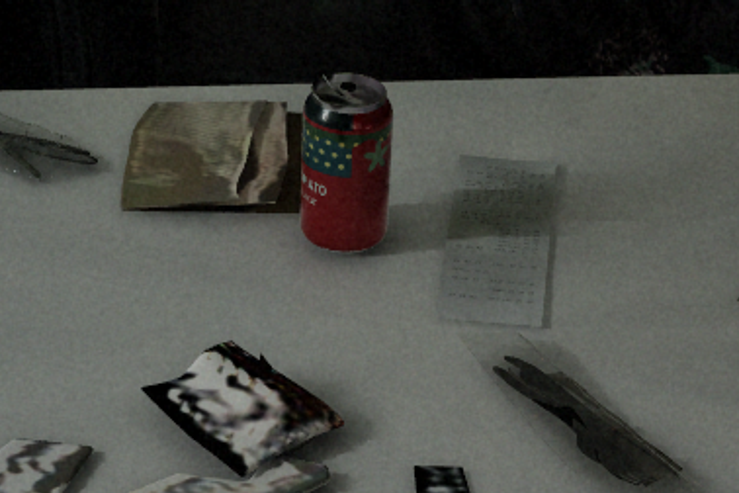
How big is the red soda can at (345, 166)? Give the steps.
Real span ≈ 13.2 cm
Opposite edges: (344, 252), (348, 72)
Span in pixels = √((348 - 344)² + (252 - 72)²) = 180 px
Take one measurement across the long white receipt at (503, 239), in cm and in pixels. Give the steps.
Real span ≈ 7.8 cm
Opposite edges: (448, 235), (549, 244)
Span in pixels = √((549 - 448)² + (244 - 235)²) = 101 px
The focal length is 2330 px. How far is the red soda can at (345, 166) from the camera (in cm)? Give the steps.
Distance from the camera = focal length × real span / span in pixels = 2330 × 13.2 / 180 = 170.9 cm
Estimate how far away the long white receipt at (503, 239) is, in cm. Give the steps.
Distance from the camera = focal length × real span / span in pixels = 2330 × 7.8 / 101 = 179.9 cm
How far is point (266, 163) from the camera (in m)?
1.83
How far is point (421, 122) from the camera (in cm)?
192.7
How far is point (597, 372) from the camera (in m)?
1.65
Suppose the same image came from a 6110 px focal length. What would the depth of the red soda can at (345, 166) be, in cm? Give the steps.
Distance from the camera = focal length × real span / span in pixels = 6110 × 13.2 / 180 = 448.1 cm
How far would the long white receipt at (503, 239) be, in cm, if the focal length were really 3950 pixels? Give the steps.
Distance from the camera = focal length × real span / span in pixels = 3950 × 7.8 / 101 = 305.0 cm
